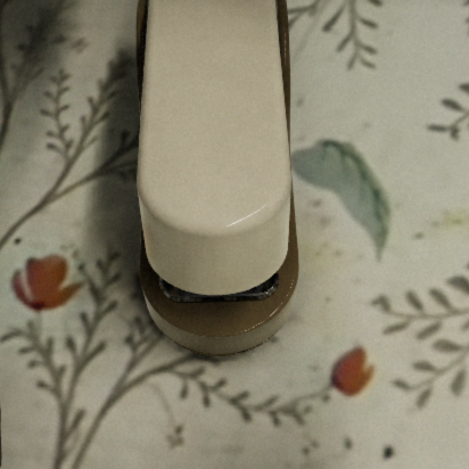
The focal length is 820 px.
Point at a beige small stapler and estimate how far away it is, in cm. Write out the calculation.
Location: (198, 217)
Edge pixels: (136, 179), (291, 175)
Size in the image = sqrt((291 - 136)^2 + (179 - 175)^2) = 155 px
Actual size ≈ 2.1 cm
Depth = focal length * actual size / size in the image = 820 * 2.1 / 155 = 11.1 cm
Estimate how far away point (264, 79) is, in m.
0.123
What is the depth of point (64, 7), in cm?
18.2
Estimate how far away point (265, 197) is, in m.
0.110
